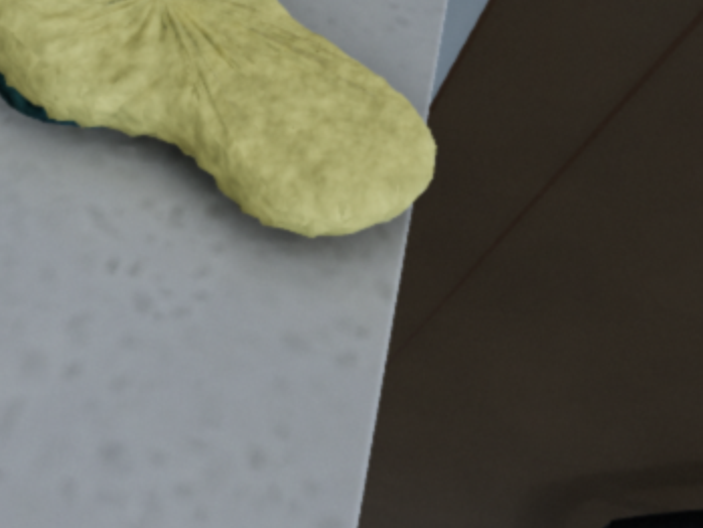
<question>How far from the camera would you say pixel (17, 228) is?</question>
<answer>Around 0.093 metres</answer>
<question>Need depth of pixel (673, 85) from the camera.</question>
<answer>Around 0.208 metres</answer>
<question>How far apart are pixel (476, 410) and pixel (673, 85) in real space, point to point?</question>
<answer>Around 0.252 metres</answer>
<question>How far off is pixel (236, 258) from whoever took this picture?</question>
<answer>Around 0.102 metres</answer>
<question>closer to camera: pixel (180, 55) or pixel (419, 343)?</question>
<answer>Pixel (180, 55)</answer>
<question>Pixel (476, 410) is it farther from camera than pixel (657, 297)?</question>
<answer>Yes</answer>
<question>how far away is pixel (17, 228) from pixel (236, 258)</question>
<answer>Around 0.036 metres</answer>
